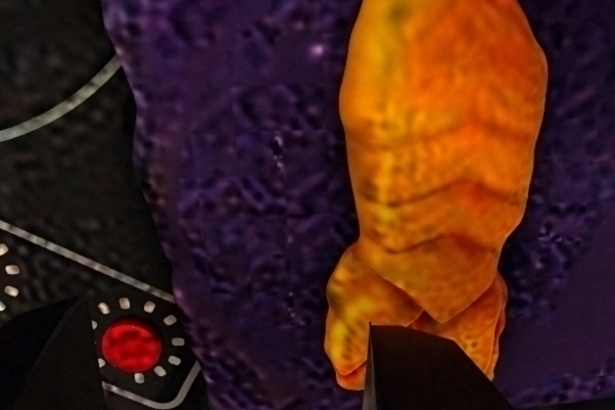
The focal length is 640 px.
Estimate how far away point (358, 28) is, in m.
0.095
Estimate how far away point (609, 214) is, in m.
0.115
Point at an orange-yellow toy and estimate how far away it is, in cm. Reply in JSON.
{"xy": [457, 57], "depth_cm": 8.9}
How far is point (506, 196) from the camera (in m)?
0.097
